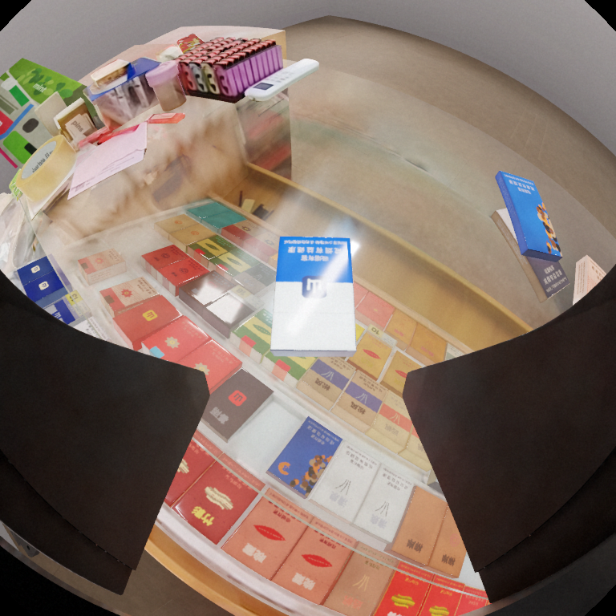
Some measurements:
3D dist point (532,495) to the red pack at (204,500) (millimetres) = 272
camera range gap the blue patterned cigarette pack at (521,205) over point (244,573) (millimetres) = 31
more distant of point (44,139) / the red pack at (204,500) = point (44,139)
